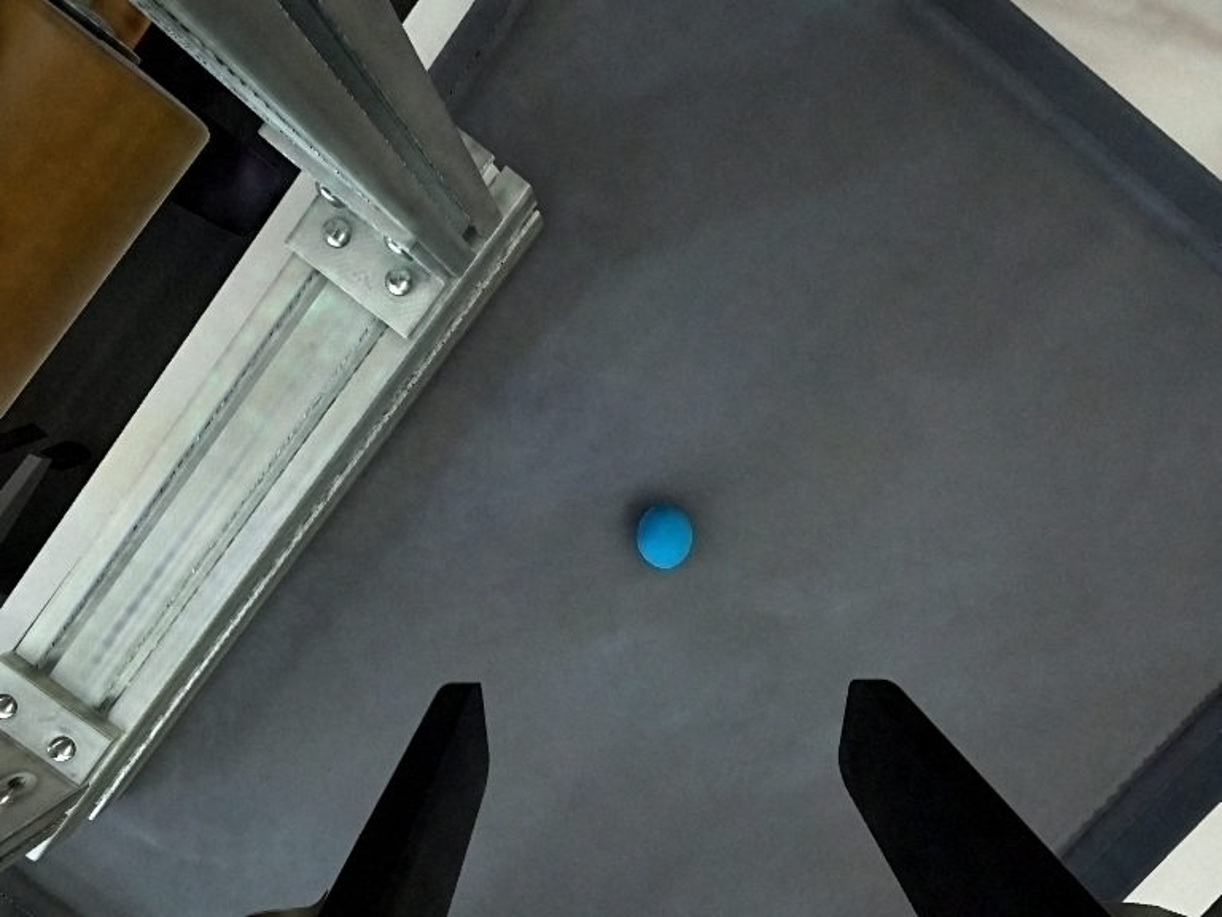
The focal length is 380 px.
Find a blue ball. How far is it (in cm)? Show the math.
Position in the image: (672, 535)
Edges: (644, 516), (684, 557)
Size in pixels = sqrt((684 - 644)^2 + (557 - 516)^2) = 57 px
True size: about 3.2 cm
Distance from the camera = focal length * true size / size in pixels = 380 * 3.2 / 57 = 21.3 cm
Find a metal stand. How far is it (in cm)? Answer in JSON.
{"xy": [80, 704], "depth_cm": 20.9}
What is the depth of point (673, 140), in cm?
22.4
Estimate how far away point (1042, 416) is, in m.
0.229
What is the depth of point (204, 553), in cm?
20.5
